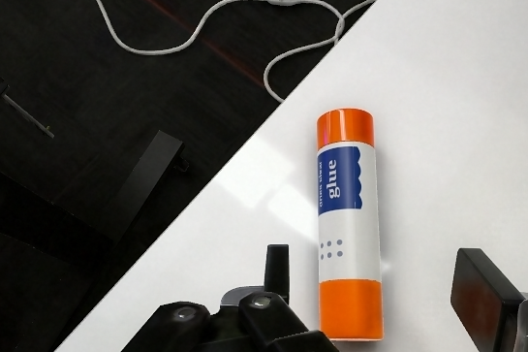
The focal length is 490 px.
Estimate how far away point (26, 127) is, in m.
1.241
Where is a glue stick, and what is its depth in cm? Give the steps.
Pixel: (346, 156)
Edges: (346, 108), (350, 279)
Apparent span = √((350 − 346)² + (279 − 108)²) = 171 px
Physical span ≈ 7.8 cm
Distance = focal length × physical span / apparent span = 490 × 7.8 / 171 = 22.4 cm
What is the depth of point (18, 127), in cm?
124.2
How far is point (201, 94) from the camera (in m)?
1.232
